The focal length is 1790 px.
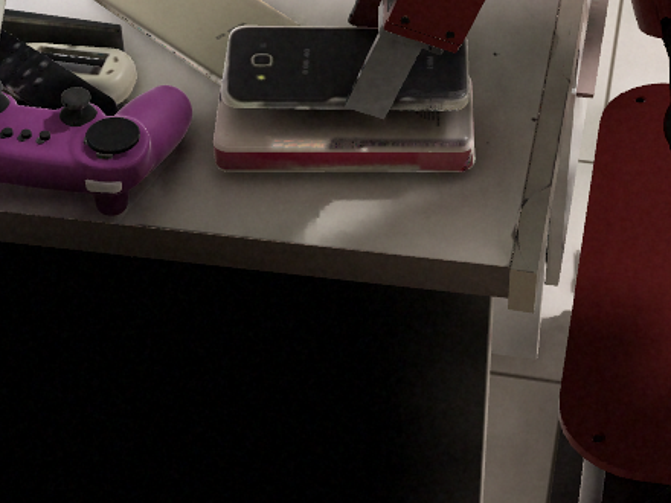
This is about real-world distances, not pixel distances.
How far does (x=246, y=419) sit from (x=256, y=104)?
220 millimetres

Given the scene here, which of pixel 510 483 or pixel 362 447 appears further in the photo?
pixel 510 483

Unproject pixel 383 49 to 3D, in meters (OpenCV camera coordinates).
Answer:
(0.027, -0.112, 0.997)

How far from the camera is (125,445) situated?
46.79 inches

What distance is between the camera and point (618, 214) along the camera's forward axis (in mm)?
1742

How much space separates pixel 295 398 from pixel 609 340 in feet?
1.863

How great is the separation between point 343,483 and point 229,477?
78 mm

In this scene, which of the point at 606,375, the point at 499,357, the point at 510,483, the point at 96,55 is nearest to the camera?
the point at 96,55

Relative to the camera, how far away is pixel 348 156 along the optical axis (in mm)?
1054

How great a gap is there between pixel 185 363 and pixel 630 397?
1.886ft

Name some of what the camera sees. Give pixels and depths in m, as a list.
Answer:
- purple game controller [69, 163]: 1.017 m

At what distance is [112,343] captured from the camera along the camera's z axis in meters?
1.120

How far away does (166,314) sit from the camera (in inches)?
42.98

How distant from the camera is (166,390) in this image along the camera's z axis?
1.141 metres

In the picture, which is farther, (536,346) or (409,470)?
(536,346)

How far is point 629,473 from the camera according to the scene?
151.1 cm

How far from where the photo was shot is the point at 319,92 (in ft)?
3.409

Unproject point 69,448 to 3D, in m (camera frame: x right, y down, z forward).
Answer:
(-0.178, 0.132, 1.203)
